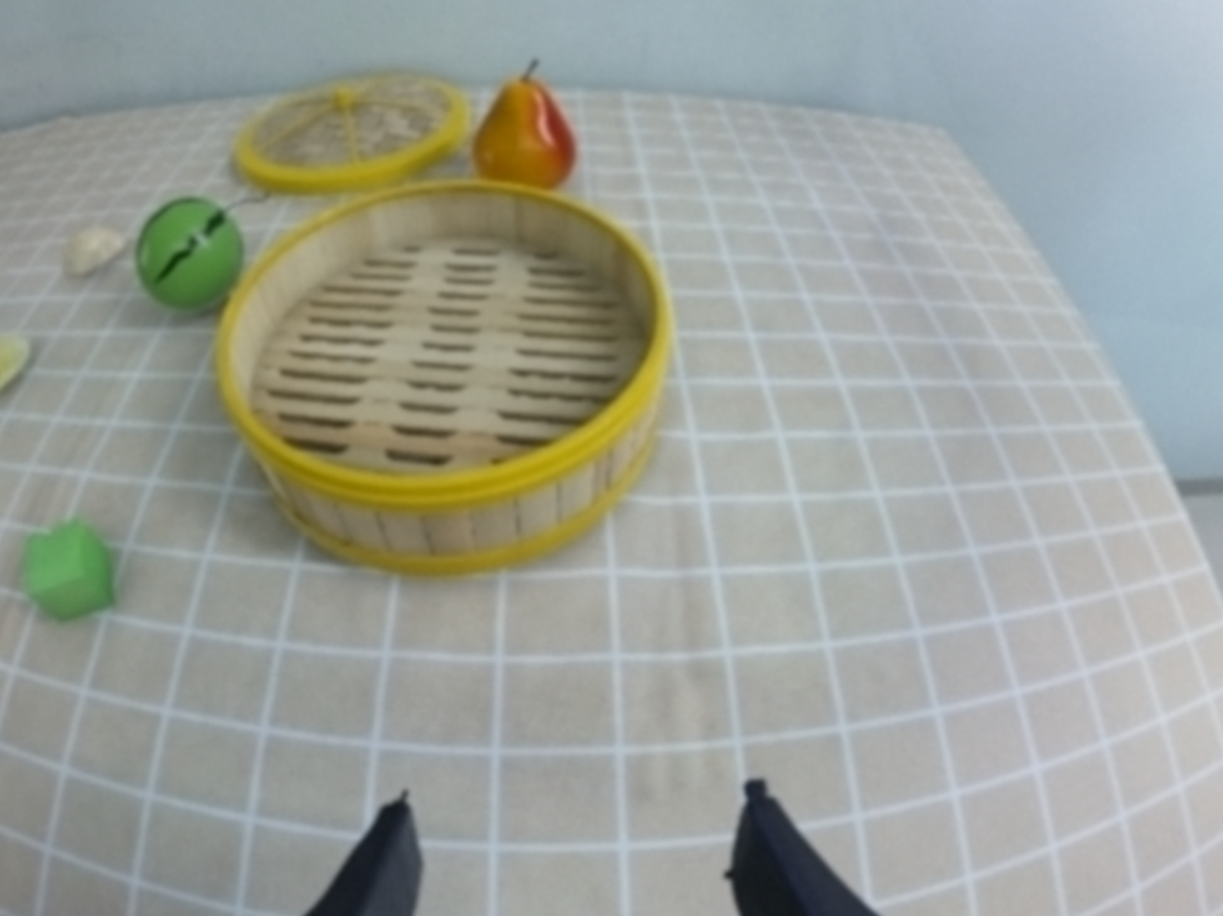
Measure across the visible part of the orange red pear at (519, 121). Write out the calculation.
Actual size ~ 6.5 cm
Endpoints: (484, 116), (573, 131)
Size in the image = sqrt((573 - 484)**2 + (131 - 116)**2) = 90 px
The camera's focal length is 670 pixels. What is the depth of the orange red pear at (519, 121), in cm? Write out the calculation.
Distance = focal length * actual size / size in the image = 670 * 6.5 / 90 = 48.4 cm
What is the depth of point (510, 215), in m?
0.40
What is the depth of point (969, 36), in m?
0.56
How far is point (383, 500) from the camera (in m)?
0.24
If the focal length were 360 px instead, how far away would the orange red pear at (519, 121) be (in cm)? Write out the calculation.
Distance = focal length * actual size / size in the image = 360 * 6.5 / 90 = 26.0 cm
